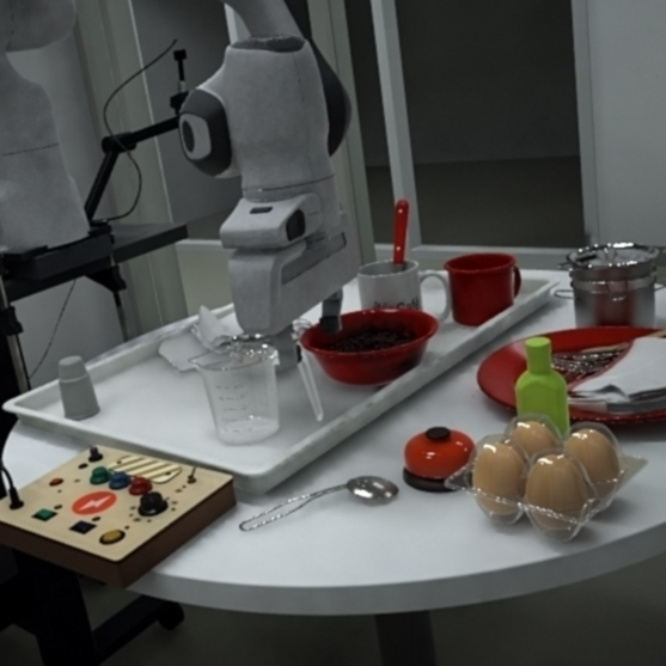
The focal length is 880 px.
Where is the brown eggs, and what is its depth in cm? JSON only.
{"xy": [564, 492], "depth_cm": 64.1}
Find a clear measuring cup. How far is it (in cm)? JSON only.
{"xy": [236, 409], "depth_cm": 90.8}
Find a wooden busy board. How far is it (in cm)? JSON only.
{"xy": [98, 490], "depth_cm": 82.2}
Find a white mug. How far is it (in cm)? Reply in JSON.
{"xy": [401, 287], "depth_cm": 111.2}
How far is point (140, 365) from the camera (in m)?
1.237
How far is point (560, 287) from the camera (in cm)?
127.6
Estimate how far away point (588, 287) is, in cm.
102.2
